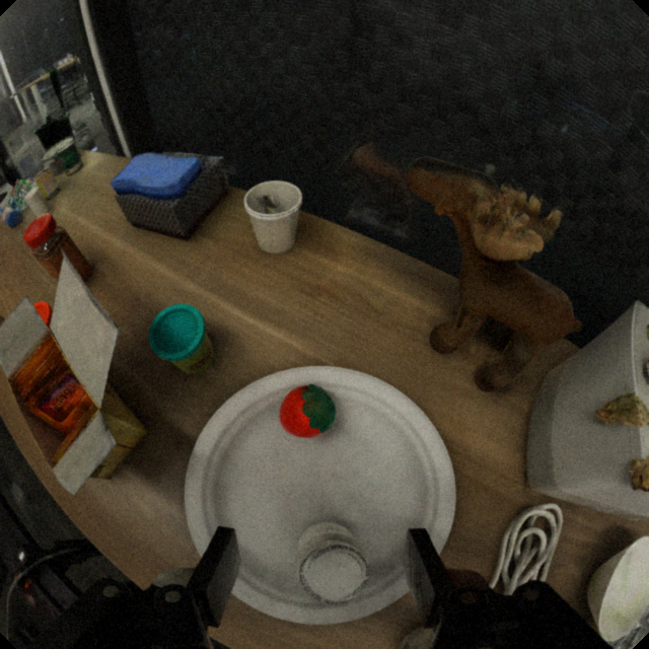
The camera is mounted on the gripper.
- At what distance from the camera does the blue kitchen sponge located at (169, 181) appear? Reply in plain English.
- The distance between the lens and the blue kitchen sponge located at (169, 181) is 28.7 cm.
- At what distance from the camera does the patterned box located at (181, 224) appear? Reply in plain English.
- The distance between the lens and the patterned box located at (181, 224) is 32.4 cm.
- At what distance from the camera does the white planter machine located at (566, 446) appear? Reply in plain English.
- The distance between the lens and the white planter machine located at (566, 446) is 18.4 cm.
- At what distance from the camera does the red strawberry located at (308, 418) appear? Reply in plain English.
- The distance between the lens and the red strawberry located at (308, 418) is 21.6 cm.
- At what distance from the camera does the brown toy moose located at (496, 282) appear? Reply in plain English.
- The distance between the lens and the brown toy moose located at (496, 282) is 20.4 cm.
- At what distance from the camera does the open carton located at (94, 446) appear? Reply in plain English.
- The distance between the lens and the open carton located at (94, 446) is 15.2 cm.
